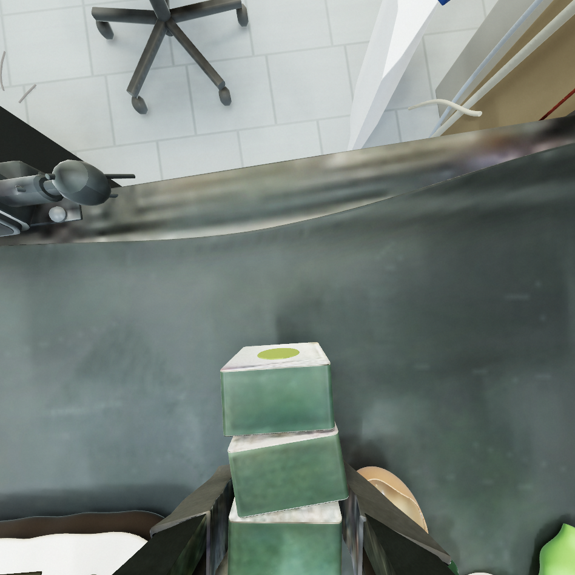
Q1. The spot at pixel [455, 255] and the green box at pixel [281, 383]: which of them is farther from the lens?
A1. The spot at pixel [455, 255]

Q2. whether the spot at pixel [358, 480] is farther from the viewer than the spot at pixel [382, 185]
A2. No

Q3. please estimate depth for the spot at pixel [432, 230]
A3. 13.2 cm

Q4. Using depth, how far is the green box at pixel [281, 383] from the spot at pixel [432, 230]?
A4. 13.3 cm

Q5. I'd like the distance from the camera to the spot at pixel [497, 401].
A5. 12.6 cm

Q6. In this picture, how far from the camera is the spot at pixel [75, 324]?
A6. 13.3 cm

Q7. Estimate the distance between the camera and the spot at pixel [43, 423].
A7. 13.0 cm

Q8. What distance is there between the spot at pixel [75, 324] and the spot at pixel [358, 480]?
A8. 17.3 cm

